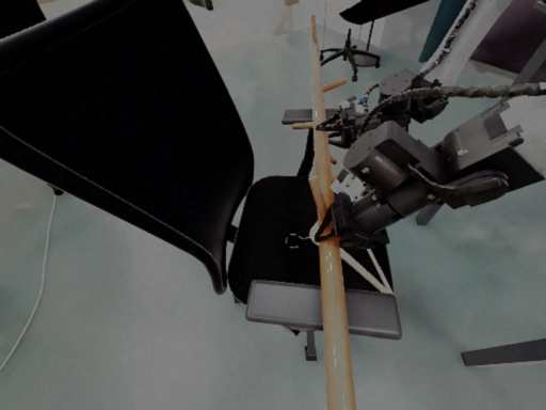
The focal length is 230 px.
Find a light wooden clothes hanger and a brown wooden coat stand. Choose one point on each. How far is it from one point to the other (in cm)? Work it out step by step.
Light wooden clothes hanger: pixel (354, 263), depth: about 65.7 cm
Brown wooden coat stand: pixel (338, 393), depth: about 28.1 cm
Difference in the image plane: about 16.7 cm
Depth difference = 65.7 - 28.1 = 37.6 cm
Distance = sqrt(difference in the image plane^2 + depth difference^2) = sqrt(16.7^2 + 37.6^2) = 41.1 cm
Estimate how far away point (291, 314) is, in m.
0.387
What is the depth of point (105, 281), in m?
1.187
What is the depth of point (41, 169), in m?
0.252
